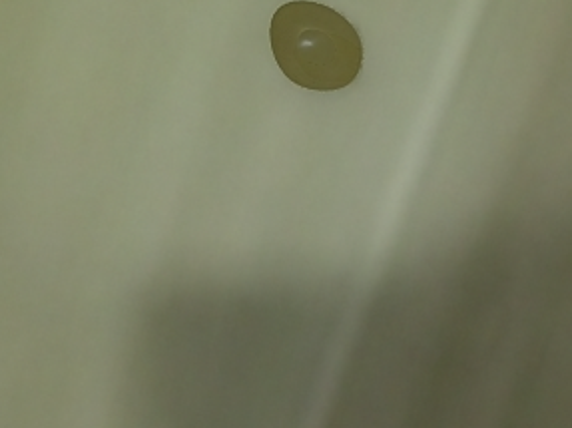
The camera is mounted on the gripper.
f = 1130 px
Q: How wide should I open the fingers to get around the small polished stone seen at (297,40)? [cm]
A: 1.5
Q: What's the z-distance of the small polished stone seen at (297,40) from the camera? [cm]
A: 18.4
